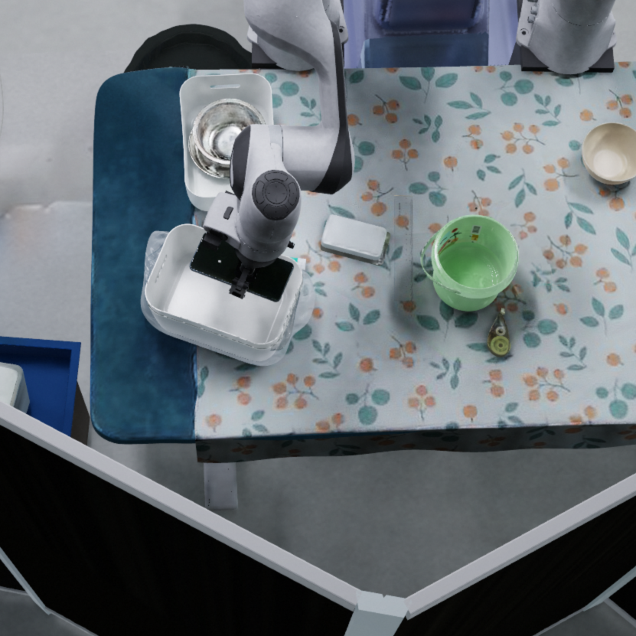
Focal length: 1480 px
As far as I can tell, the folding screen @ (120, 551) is 1.83 m from the camera.
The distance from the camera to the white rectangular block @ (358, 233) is 2.60 m.
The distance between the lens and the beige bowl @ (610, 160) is 2.69 m.
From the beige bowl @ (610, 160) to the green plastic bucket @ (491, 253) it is 0.30 m.
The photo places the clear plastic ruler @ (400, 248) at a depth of 2.61 m.
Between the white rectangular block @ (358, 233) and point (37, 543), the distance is 0.81 m.
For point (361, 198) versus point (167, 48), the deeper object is point (167, 48).
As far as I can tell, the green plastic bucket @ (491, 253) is 2.60 m from the camera.
